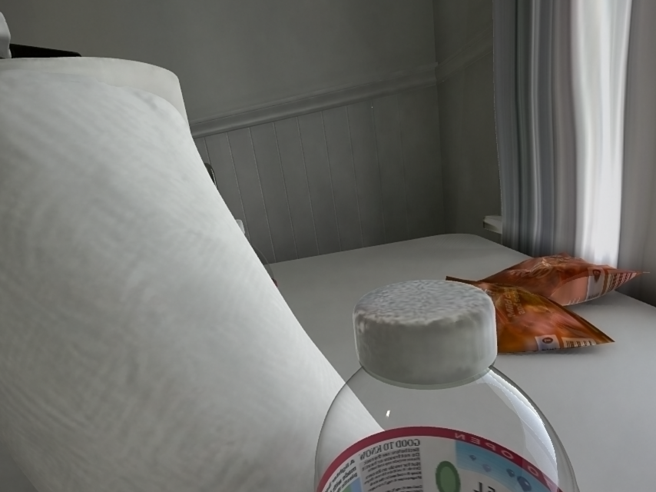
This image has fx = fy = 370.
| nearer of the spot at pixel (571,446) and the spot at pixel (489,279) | the spot at pixel (571,446) |
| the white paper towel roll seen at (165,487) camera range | 12.2 centimetres |
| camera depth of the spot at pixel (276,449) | 13.1 centimetres |
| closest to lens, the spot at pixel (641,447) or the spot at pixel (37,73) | the spot at pixel (37,73) |
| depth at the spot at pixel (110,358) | 12.2 centimetres |
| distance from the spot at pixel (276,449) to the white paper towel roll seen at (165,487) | 4.5 centimetres |
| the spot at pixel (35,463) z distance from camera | 13.3 centimetres |
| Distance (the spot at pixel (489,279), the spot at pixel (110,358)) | 58.4 centimetres |
